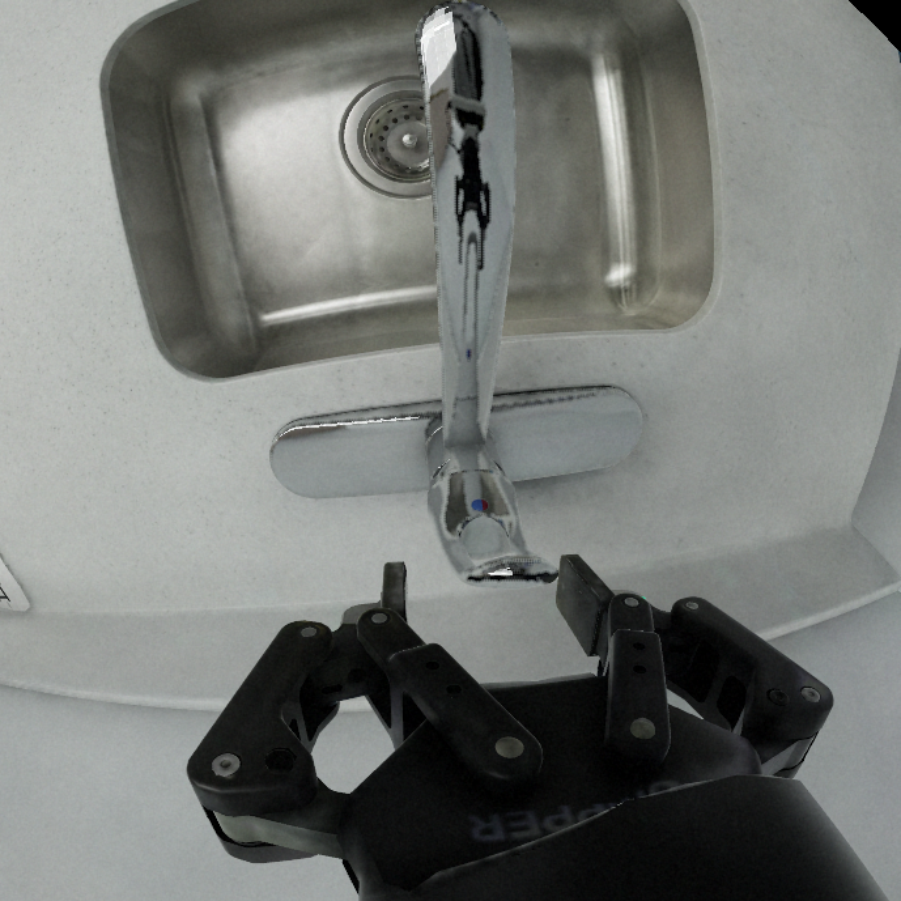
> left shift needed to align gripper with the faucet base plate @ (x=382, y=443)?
Yes
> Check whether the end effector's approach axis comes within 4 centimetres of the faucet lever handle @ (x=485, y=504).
Yes
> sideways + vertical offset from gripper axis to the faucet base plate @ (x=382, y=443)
To line the gripper up with the faucet base plate @ (x=382, y=443) in its own frame, it should move 4.0 centimetres left and 2.6 centimetres up.
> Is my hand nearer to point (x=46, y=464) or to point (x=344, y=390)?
Between point (x=344, y=390) and point (x=46, y=464), the end-of-arm tool is nearest to point (x=344, y=390).
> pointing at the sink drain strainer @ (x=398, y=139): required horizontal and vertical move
To line the gripper up with the sink drain strainer @ (x=398, y=139), it should move 3.0 centimetres left and 29.3 centimetres up.
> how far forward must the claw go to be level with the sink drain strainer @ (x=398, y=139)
For the fingertips to be even with the sink drain strainer @ (x=398, y=139), the arm must advance 26.1 centimetres.
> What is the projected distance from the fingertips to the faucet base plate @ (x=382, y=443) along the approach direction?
For the fingertips to be even with the faucet base plate @ (x=382, y=443), the arm must advance 13.0 centimetres.
